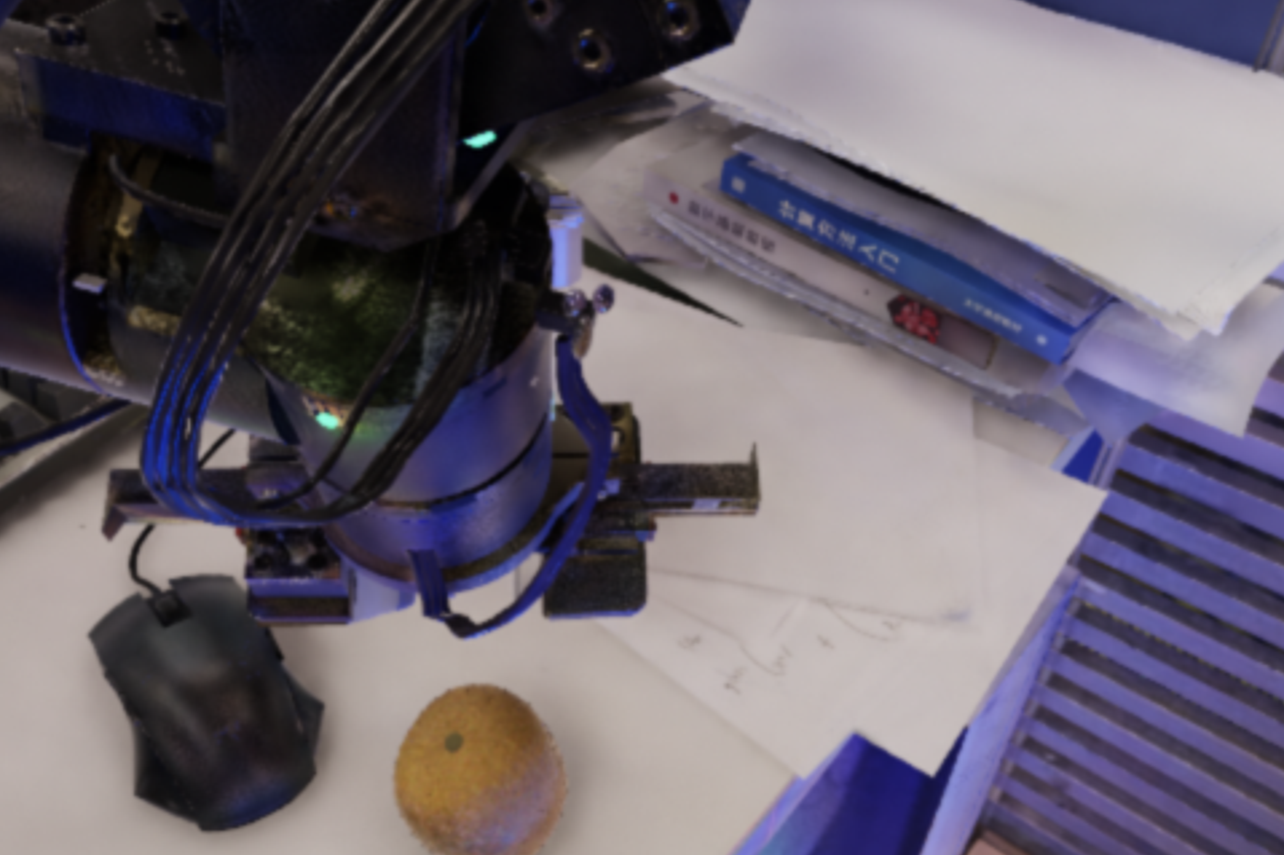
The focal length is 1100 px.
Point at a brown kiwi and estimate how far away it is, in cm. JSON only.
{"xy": [451, 754], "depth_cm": 34.0}
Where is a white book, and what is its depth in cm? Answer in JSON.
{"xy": [690, 172], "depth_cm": 69.5}
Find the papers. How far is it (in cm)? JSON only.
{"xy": [1057, 159], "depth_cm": 57.5}
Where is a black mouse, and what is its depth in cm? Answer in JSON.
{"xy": [223, 738], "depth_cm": 38.2}
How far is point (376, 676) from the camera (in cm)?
44.4
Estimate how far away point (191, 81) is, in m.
0.165
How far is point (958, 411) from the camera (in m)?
0.593
